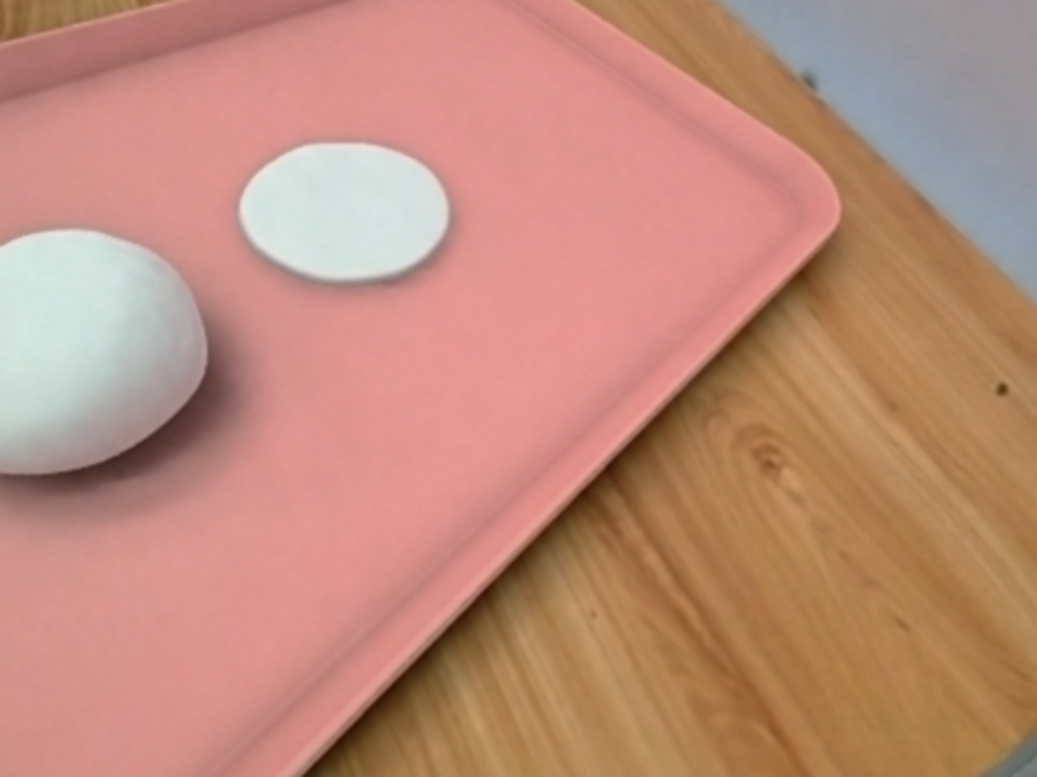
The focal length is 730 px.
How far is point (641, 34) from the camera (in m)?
0.351
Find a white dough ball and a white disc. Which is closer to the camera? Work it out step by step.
White dough ball: at (42, 384), depth ~ 14.4 cm
White disc: at (335, 192), depth ~ 22.9 cm
Comparison: 14.4 < 22.9
Closer to the camera: white dough ball
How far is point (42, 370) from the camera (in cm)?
14.5
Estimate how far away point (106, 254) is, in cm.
16.3
